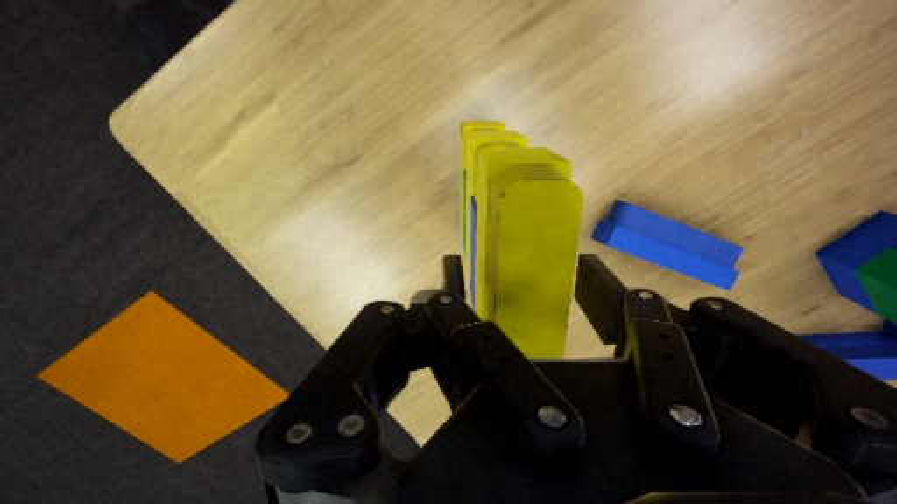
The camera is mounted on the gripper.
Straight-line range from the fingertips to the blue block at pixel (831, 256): three hundred seventy-two millimetres.
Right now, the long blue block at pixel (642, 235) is two hundred three millimetres from the gripper tips.
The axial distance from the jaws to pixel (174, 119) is one hundred seventy-two millimetres.
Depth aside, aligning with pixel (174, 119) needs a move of two hundred fifty millimetres to the left and fifty-five millimetres up.
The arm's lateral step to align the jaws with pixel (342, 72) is one hundred twelve millimetres to the left.
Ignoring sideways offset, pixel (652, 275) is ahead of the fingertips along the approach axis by one hundred eighty-one millimetres.
